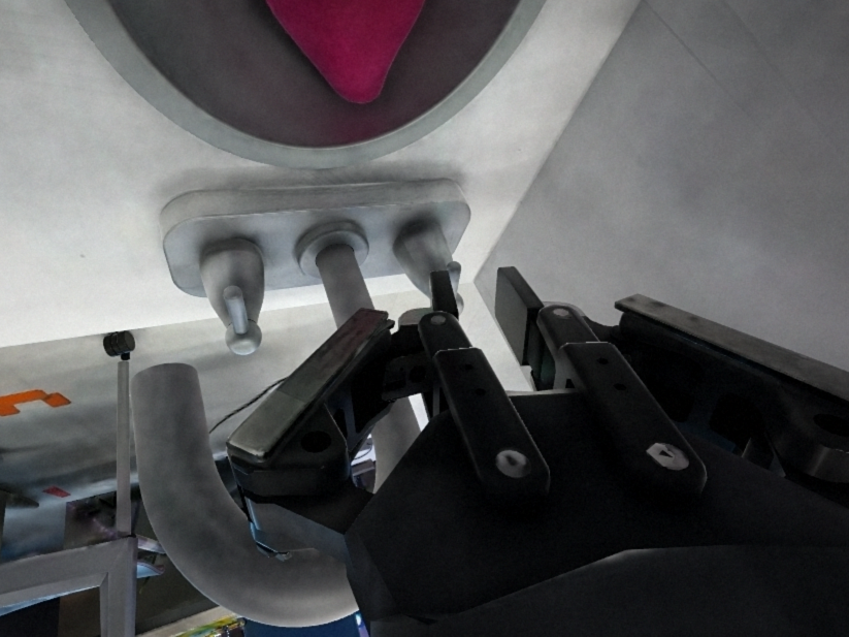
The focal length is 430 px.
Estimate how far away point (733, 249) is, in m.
0.157
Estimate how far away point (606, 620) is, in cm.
3.9
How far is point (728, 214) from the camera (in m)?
0.157
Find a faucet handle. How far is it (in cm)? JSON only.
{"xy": [233, 280], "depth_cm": 18.5}
